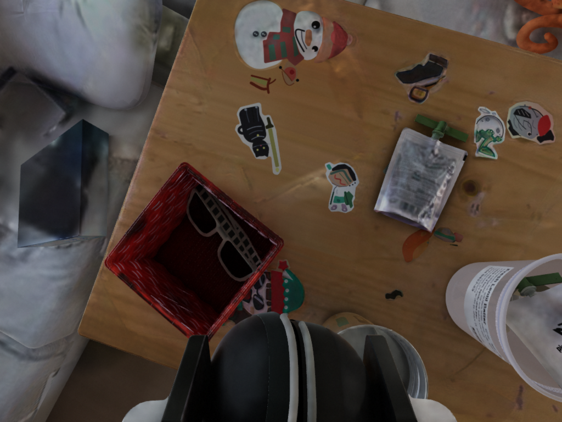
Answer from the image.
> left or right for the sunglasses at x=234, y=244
Left.
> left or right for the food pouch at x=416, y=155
Right.
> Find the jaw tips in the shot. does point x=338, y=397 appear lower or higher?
Lower.
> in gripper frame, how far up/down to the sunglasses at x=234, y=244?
70 mm down.
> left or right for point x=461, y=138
Right.
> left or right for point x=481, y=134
Right.
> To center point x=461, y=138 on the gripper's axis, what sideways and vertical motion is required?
213 mm right, 33 mm up.
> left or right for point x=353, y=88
Right.
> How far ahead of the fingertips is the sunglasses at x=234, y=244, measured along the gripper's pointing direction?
Approximately 229 mm.
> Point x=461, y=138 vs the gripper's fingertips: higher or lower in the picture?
Higher.
